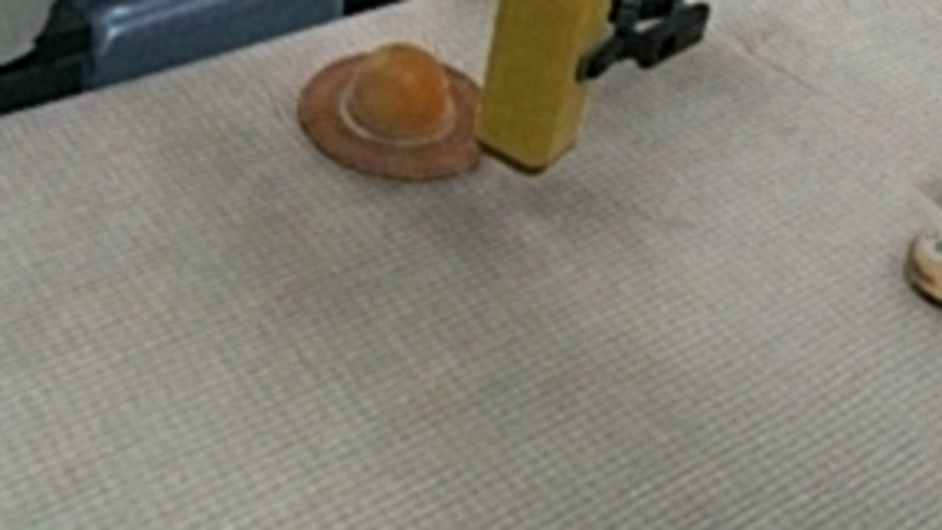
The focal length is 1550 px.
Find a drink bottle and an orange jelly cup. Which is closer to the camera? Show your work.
Drink bottle: at (531, 21), depth ≈ 95.2 cm
Orange jelly cup: at (387, 106), depth ≈ 116.0 cm
Depths: 95.2 < 116.0
Answer: drink bottle
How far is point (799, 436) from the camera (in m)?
1.019
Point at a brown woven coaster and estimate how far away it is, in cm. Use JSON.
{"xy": [325, 83], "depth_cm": 121.9}
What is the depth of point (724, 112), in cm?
126.1
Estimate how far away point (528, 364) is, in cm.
103.7
